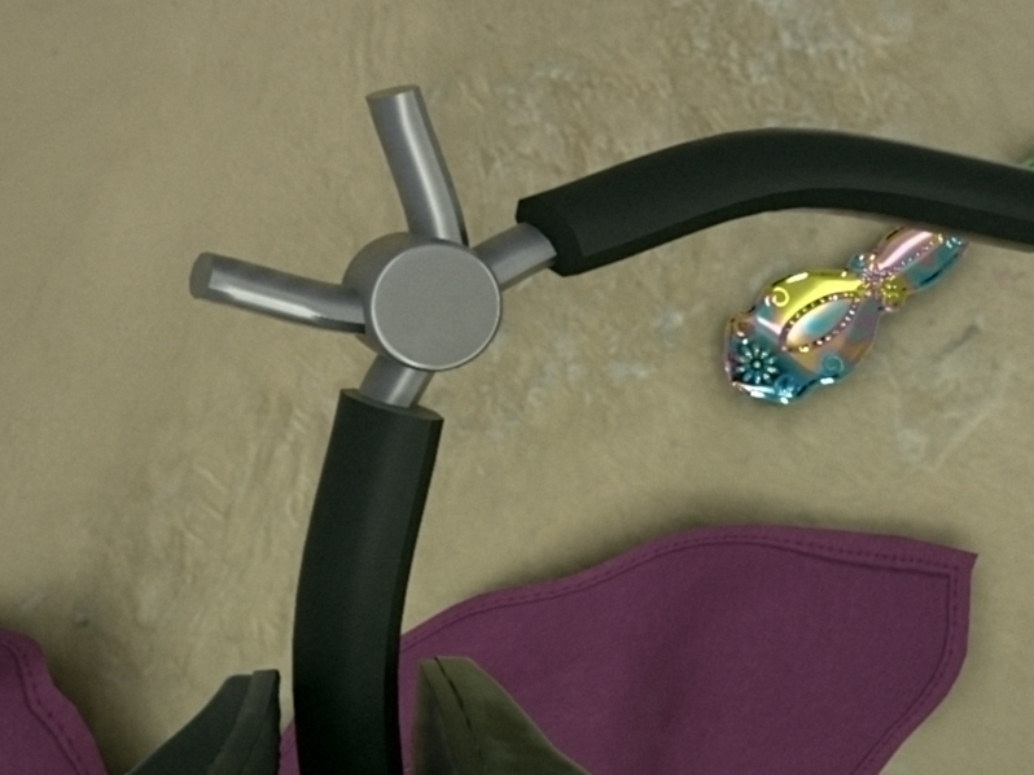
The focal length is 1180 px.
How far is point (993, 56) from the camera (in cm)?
26.9
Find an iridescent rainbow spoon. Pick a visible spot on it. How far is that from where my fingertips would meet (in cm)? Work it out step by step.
Where the fingertips would meet: at (358, 632), depth: about 12.3 cm
Iridescent rainbow spoon: at (814, 329), depth: about 25.8 cm
Forward = object depth - fingertip depth = 25.8 - 12.3 = 13.5 cm
Right of the fingertips: about 9.7 cm
Down from the fingertips: about -2.6 cm
Distance = sqrt(forward^2 + right^2 + down^2) = sqrt(13.5^2 + 9.7^2 + (-2.6)^2) = 16.8 cm
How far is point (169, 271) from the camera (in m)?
0.280
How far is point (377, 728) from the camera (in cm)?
12.2
